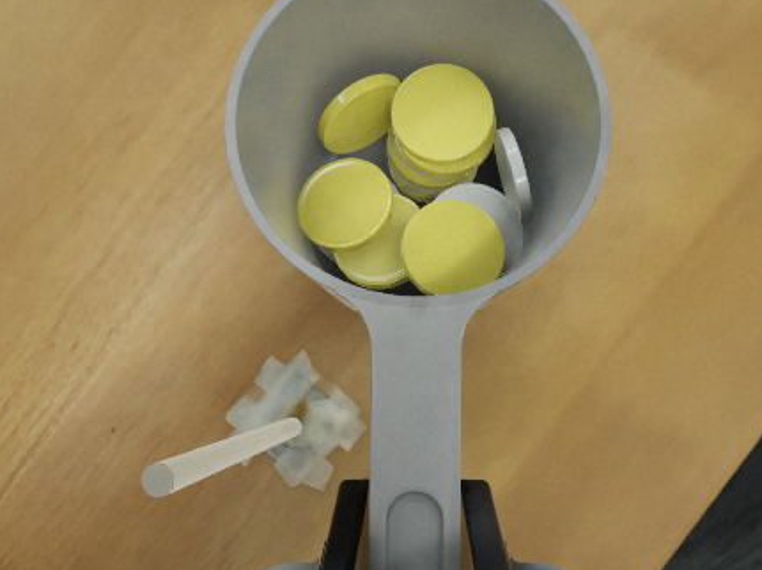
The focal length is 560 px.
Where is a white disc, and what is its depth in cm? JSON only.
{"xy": [520, 186], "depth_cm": 15.2}
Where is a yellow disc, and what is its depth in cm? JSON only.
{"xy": [447, 108], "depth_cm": 15.8}
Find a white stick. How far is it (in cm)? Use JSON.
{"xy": [181, 468], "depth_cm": 12.7}
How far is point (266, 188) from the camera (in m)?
0.139
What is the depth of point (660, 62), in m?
0.224
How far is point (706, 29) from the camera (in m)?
0.224
